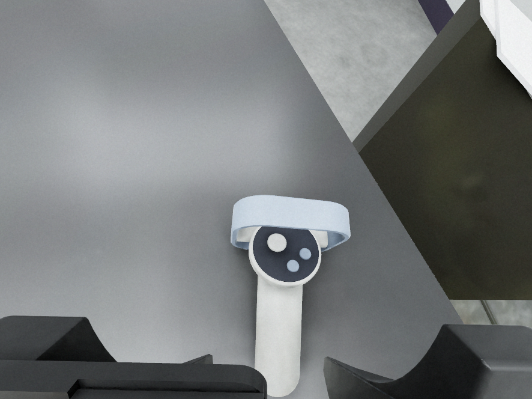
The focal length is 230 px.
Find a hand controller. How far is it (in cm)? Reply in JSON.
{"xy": [286, 261], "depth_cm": 16.8}
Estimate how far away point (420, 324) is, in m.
0.216
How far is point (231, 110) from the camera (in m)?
0.263
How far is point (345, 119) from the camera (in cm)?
135.2
